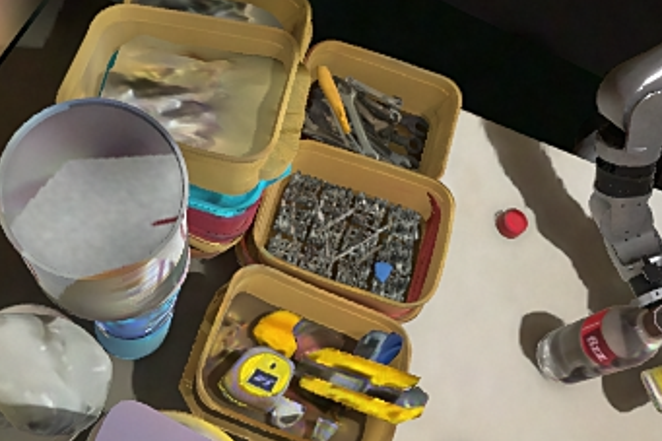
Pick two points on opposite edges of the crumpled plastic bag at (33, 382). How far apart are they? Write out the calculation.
Real size ≈ 9.2 cm
Edge pixels: (33, 313), (33, 434)
Apparent size = 434 - 313 = 121 px
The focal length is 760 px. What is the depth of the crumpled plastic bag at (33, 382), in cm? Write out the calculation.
Distance = focal length * real size / apparent size = 760 * 9.2 / 121 = 57.8 cm
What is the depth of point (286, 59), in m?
0.729
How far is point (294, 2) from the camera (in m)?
0.900
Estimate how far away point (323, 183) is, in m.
0.916
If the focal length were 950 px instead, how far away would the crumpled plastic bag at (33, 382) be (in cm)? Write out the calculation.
Distance = focal length * real size / apparent size = 950 * 9.2 / 121 = 72.2 cm
